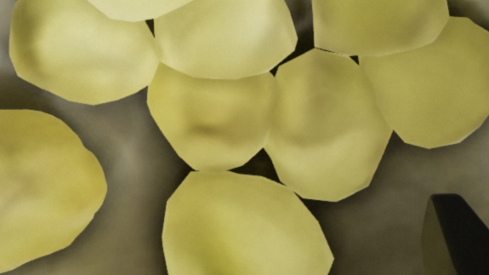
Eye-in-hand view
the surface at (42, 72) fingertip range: 0.085 metres
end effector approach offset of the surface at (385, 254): 0.065 metres
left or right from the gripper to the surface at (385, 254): right
